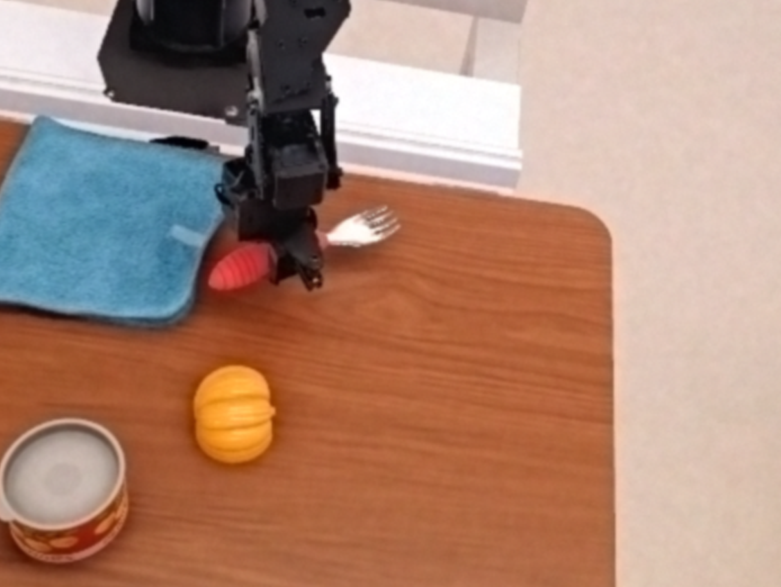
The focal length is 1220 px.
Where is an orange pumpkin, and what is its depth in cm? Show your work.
Pixel: (236, 425)
Edges: (234, 365), (234, 462)
Size in the image = 462 - 365 = 97 px
Actual size ≈ 5.9 cm
Distance = focal length · actual size / size in the image = 1220 · 5.9 / 97 = 74.2 cm
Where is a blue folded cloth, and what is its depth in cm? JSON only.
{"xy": [132, 242], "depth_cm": 81.7}
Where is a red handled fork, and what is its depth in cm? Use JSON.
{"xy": [240, 272], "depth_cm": 77.9}
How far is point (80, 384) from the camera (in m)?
0.76
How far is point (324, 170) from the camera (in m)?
0.68
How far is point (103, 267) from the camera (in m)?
0.80
